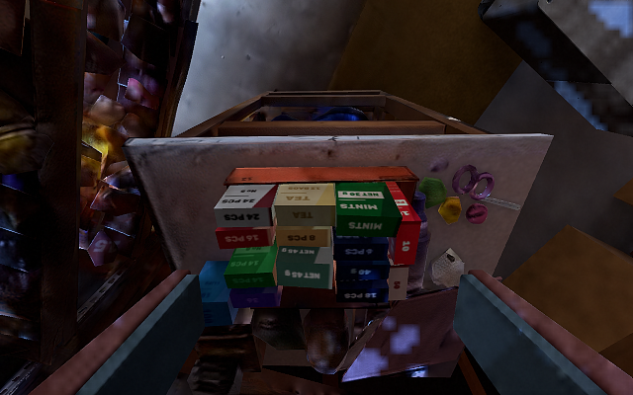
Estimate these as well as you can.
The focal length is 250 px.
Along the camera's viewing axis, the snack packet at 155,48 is 54.5 cm out.
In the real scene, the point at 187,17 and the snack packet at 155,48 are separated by 10.7 cm, point to point.
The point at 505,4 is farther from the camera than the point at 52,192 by 23.4 cm.
